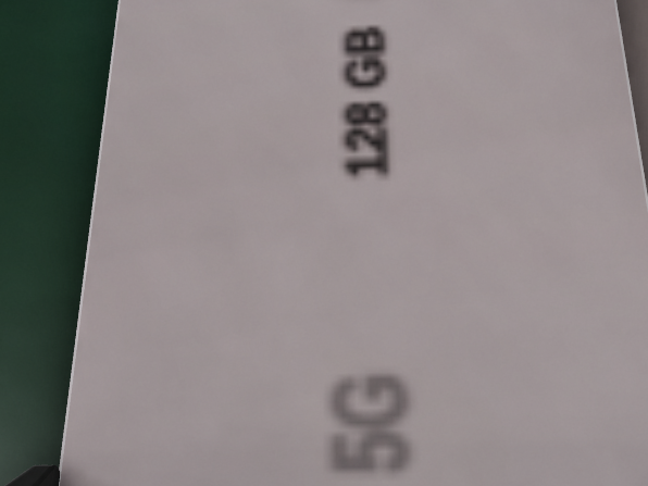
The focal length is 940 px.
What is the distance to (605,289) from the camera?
0.393ft

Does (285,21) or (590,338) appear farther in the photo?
(285,21)

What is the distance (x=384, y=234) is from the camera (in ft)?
0.41

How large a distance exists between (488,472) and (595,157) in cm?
4.6

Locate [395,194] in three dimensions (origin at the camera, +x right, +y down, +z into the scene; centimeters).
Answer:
(1.0, -0.7, 12.8)

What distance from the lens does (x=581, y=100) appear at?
0.434ft

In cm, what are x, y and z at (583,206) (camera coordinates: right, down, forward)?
(3.5, -0.5, 12.5)

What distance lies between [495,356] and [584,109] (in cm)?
3.9

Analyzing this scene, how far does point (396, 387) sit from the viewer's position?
0.12 m

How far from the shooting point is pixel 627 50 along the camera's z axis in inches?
5.90

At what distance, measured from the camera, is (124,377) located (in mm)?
119

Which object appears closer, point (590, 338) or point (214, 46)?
point (590, 338)

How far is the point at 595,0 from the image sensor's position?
5.51 inches

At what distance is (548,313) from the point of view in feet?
0.39

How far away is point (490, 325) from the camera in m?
0.12

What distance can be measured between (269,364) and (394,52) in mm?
51

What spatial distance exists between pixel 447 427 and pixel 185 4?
0.249 feet

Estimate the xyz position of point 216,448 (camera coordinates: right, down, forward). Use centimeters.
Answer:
(-1.3, 2.5, 11.4)

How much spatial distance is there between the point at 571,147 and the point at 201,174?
0.05 metres

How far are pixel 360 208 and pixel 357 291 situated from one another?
12 millimetres

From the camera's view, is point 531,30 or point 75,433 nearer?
point 75,433
